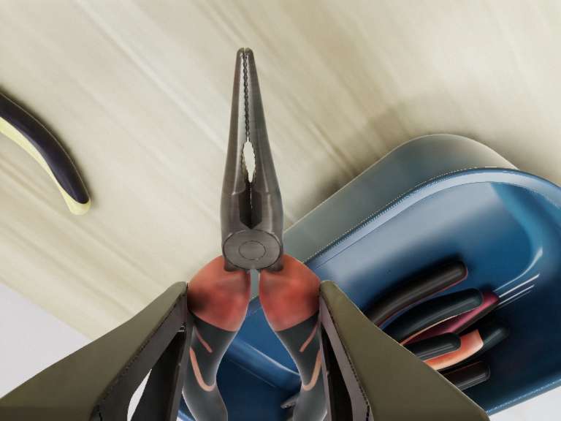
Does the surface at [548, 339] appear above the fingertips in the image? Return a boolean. false
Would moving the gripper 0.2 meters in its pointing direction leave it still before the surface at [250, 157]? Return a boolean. false
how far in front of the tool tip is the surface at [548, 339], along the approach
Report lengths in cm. 8.0 centimeters
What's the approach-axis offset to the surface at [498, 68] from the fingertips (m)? 0.101 meters
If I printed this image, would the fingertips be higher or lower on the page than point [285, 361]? higher
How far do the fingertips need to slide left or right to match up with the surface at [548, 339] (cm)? 16.1 centimeters right
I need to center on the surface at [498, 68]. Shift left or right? right
